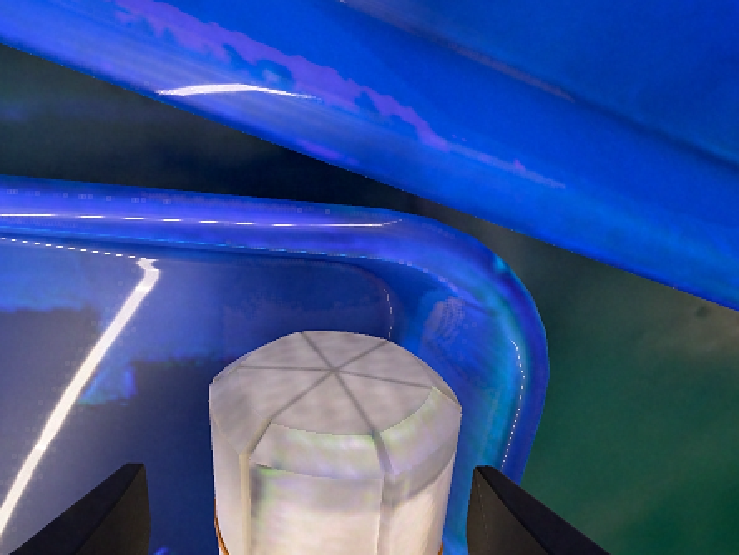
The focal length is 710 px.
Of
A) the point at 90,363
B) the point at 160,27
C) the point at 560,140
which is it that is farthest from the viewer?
the point at 90,363

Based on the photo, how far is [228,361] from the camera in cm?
13.8

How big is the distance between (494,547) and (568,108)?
0.070m

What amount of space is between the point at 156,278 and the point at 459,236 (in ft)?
0.193

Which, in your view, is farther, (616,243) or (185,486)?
(185,486)

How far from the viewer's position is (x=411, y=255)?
0.102 meters

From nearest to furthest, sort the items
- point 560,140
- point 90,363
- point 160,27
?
point 160,27 < point 560,140 < point 90,363

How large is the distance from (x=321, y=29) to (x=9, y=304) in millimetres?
77

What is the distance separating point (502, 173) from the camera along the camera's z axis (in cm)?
9.9

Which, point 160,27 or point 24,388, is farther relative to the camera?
point 24,388

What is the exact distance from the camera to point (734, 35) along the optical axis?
12.1 centimetres

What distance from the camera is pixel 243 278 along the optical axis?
0.131 m

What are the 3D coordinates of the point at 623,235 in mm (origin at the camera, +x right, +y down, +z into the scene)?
(36, -6, 104)

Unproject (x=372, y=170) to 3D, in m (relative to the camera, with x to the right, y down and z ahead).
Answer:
(0.000, -0.015, 0.096)

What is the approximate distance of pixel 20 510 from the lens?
14.5cm

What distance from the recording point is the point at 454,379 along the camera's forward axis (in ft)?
0.415

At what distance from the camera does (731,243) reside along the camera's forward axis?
10.9cm

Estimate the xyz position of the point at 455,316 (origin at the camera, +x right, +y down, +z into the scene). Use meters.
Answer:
(0.014, 0.006, 0.119)

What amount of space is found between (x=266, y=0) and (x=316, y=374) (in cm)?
5.8

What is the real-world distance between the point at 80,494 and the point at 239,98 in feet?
0.323

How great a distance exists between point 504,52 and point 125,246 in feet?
0.242

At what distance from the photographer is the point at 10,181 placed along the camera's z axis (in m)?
0.093

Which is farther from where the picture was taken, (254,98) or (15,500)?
(15,500)
